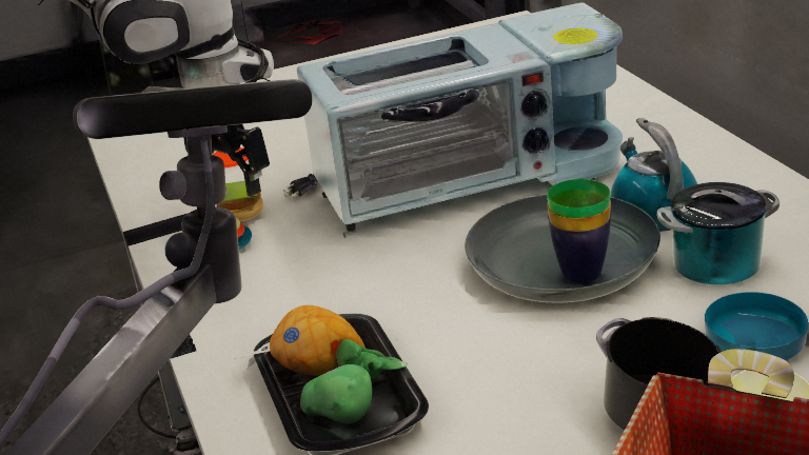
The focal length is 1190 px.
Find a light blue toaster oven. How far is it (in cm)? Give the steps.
Location: (513, 111)
Opposite edges: (309, 151), (612, 84)
Span in the image = √((612 - 309)² + (151 - 84)²) = 310 px
True span ≈ 44.0 cm
Distance = focal length · true span / span in the image = 1190 · 44.0 / 310 = 168.9 cm
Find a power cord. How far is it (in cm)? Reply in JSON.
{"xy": [294, 186], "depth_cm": 179.5}
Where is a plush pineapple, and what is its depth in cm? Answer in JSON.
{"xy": [335, 345], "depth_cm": 134.1}
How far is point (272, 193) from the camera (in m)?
1.818
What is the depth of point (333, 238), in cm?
167.1
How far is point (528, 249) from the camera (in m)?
1.576
